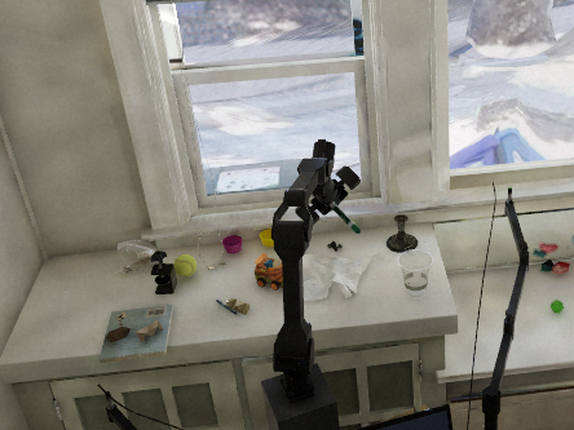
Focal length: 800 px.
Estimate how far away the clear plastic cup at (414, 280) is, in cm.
213.3
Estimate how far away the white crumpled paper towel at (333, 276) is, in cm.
221.8
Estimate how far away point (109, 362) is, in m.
2.008
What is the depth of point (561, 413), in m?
2.244
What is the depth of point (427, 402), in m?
2.226
